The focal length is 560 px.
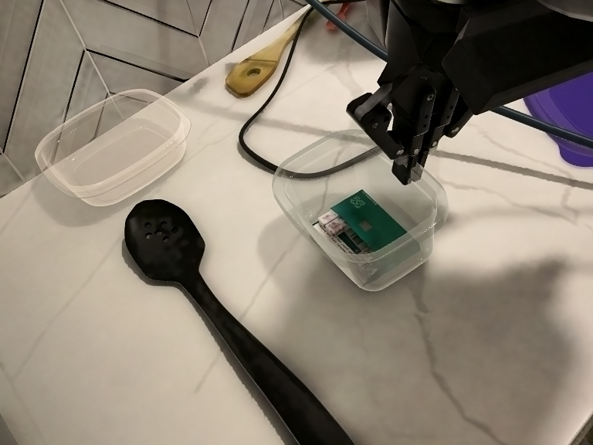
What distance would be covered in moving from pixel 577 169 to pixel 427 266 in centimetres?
17.8

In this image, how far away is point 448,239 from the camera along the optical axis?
49.7 cm

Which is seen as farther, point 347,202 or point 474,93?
point 347,202

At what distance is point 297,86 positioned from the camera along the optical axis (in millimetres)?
723

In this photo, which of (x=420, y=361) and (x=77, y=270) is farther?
(x=77, y=270)

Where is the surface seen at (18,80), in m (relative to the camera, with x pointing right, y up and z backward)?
(-0.321, 0.164, -0.646)

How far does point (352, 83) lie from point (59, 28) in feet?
1.160

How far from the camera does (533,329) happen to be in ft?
1.382

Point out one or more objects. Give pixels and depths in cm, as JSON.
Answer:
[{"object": "power cable", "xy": [527, 120], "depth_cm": 50.7}, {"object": "black slotted spoon", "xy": [164, 262], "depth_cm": 54.7}, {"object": "clear plastic container", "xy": [134, 119], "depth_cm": 73.7}, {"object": "wooden utensil", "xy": [252, 64], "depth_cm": 77.0}]

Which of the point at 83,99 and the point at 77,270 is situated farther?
the point at 83,99

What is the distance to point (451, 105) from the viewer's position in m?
0.421

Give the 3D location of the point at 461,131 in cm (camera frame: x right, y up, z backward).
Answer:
(17.5, 9.7, -59.5)

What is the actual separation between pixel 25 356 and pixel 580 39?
0.502 m

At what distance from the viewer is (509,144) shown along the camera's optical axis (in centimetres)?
56.5

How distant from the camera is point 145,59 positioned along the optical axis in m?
0.740

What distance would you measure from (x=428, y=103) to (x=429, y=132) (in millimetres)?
43

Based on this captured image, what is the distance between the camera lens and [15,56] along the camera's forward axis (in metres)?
0.632

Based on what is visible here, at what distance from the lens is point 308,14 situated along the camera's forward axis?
2.676ft
